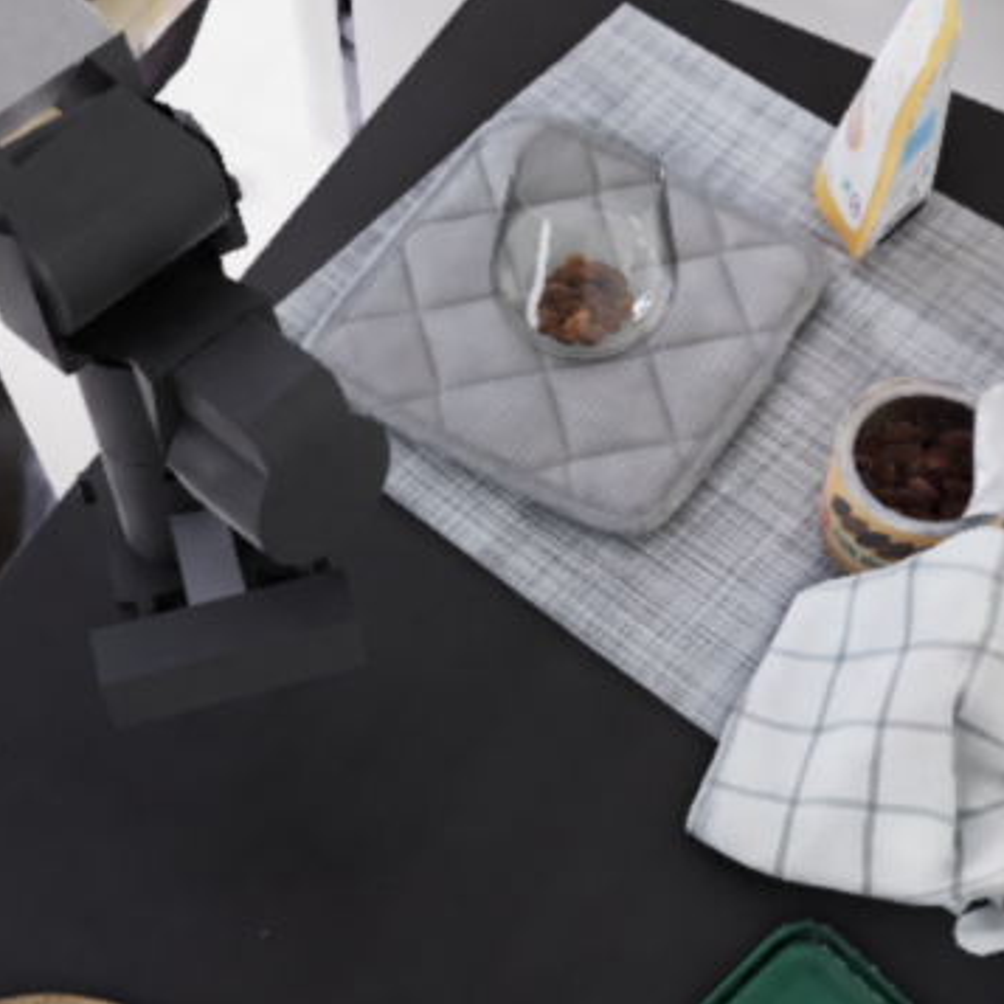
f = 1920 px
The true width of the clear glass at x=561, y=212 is 84 millimeters.
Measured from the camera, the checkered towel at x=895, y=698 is 815 millimeters away.
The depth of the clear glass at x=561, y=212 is 962 millimeters.
